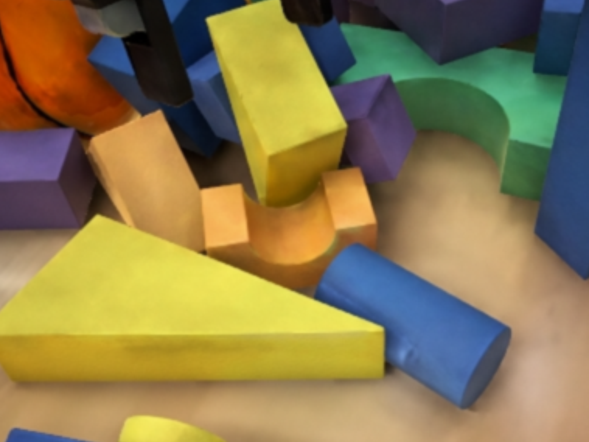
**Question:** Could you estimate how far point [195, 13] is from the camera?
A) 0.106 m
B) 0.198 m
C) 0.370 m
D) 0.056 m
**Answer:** C

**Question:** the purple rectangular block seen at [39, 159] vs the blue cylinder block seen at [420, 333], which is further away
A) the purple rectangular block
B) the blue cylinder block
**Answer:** A

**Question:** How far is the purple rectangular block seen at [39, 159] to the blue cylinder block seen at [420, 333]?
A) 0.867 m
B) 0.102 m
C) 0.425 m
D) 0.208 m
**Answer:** D

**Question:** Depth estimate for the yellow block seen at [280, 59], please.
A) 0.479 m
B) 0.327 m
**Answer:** B

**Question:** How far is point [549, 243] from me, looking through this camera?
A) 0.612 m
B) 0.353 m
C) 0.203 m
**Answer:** B

